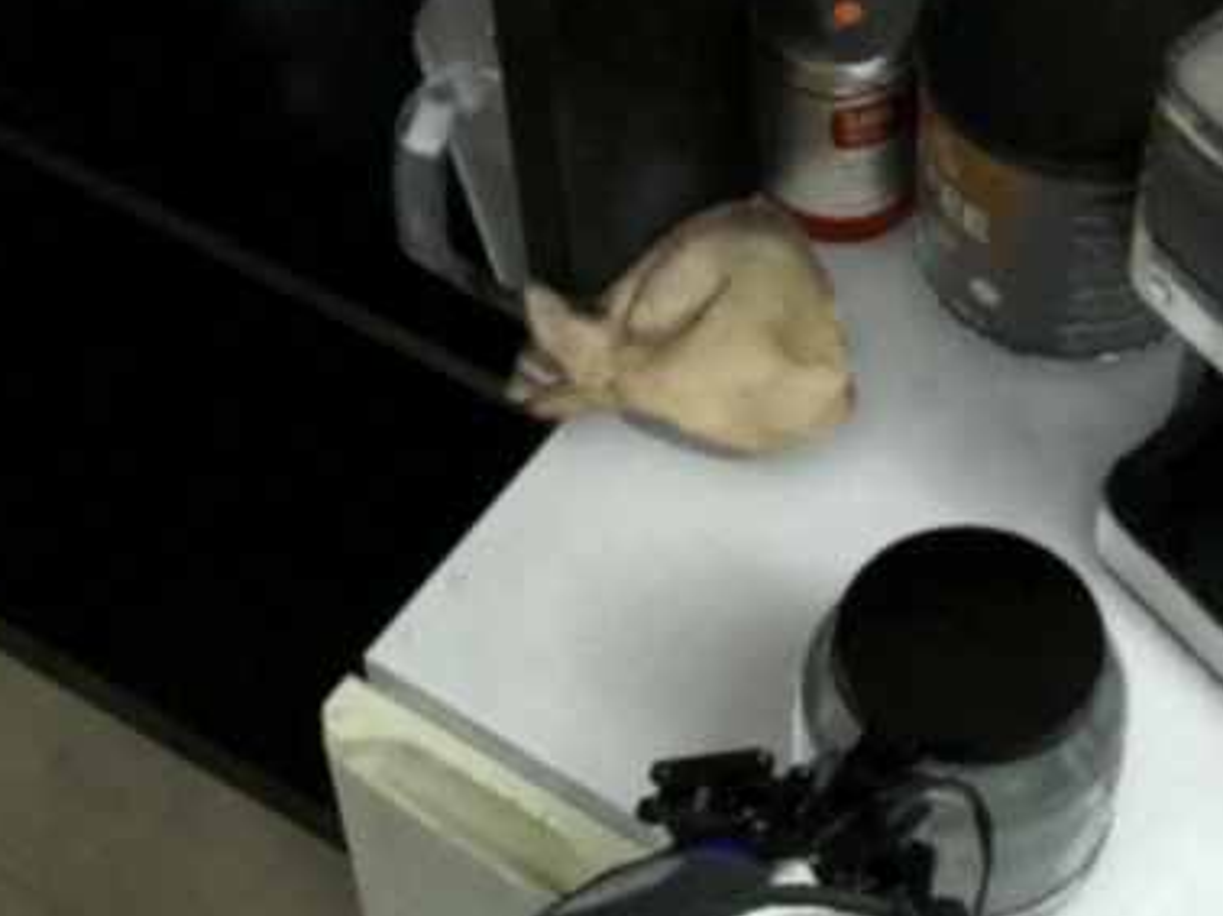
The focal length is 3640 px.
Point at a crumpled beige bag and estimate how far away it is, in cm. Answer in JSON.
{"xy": [719, 286], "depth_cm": 180.9}
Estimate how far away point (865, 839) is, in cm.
149.0
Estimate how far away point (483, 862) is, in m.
1.724
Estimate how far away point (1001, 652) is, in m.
1.569
